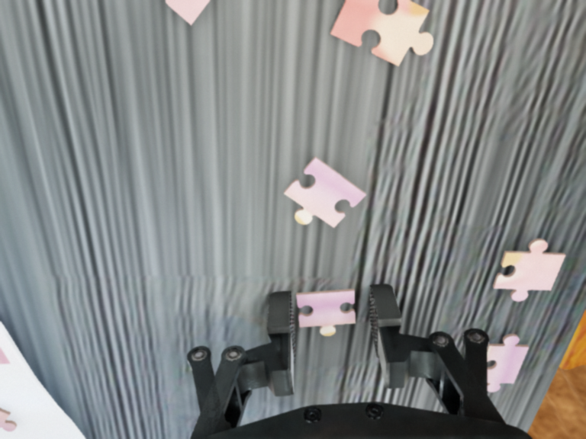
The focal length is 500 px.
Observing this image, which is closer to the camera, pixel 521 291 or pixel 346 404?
pixel 346 404

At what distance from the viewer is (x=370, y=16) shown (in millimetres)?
130

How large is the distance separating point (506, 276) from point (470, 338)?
35 mm

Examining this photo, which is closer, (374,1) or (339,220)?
(374,1)

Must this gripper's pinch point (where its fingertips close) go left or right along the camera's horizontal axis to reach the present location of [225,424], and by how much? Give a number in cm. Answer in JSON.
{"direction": "left", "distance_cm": 3.2}

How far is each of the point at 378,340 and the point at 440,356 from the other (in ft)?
0.082

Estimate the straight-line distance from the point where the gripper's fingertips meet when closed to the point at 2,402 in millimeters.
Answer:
142

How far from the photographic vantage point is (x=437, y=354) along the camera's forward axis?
15.0cm

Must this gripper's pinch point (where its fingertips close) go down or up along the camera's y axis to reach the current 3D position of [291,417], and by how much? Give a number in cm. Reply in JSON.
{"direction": "down", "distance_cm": 1.8}

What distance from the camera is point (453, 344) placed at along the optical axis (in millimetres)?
152

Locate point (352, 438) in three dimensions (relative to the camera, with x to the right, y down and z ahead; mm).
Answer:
(15, 54, 124)

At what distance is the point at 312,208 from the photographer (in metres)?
0.160

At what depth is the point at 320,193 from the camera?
0.515ft

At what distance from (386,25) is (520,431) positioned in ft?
0.353

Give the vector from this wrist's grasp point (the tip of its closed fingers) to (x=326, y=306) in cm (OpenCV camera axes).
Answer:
(-0.2, -0.2, 0.1)

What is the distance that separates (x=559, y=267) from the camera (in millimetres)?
174

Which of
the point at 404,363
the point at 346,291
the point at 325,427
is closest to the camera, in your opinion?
the point at 325,427

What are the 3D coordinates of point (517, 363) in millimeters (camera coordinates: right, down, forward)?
(89, 57, 199)

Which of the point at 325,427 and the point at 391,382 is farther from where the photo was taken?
the point at 391,382

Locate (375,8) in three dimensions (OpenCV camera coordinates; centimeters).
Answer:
(2.1, -5.4, 12.9)

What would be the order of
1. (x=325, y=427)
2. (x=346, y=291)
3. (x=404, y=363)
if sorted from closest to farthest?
(x=325, y=427), (x=404, y=363), (x=346, y=291)

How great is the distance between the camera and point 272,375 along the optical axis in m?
0.154

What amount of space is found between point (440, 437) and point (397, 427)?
1.0cm

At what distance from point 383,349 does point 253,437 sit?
0.051 meters

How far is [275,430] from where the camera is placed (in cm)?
12.8

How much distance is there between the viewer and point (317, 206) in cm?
15.9

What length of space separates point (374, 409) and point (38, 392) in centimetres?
14.2
